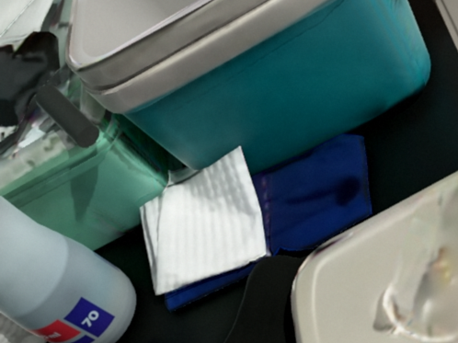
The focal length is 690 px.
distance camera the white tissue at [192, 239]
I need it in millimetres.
593mm.
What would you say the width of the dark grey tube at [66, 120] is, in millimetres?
19mm.
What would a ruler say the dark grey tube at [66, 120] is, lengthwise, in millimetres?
63mm.
